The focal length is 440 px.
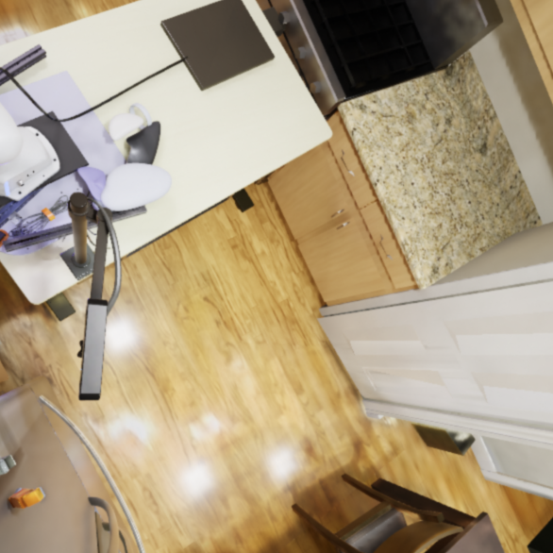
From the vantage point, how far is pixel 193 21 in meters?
1.536

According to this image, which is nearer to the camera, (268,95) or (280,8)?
(268,95)

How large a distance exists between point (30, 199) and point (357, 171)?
46.81 inches

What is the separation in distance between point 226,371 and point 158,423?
42.3 centimetres

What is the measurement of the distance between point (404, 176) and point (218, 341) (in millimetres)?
1203

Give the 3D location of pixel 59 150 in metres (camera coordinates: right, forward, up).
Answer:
(-0.610, 1.237, 0.352)

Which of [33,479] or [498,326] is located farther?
[498,326]

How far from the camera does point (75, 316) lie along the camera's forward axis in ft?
6.601

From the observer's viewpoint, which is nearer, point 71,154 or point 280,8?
point 71,154

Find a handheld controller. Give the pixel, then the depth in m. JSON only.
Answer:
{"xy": [118, 128], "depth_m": 1.291}

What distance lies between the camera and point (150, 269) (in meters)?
2.190

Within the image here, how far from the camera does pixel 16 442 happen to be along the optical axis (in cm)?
80.3

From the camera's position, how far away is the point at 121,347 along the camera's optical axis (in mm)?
2069

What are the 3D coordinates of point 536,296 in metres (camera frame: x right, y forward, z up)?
(0.783, 1.334, -0.064)

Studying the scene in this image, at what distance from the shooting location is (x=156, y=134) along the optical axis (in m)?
1.381

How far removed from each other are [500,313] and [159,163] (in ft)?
4.003

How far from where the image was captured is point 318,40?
1.695 metres

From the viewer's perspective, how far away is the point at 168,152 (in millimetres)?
1441

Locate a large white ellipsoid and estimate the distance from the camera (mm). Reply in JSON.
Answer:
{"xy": [111, 192], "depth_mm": 1245}
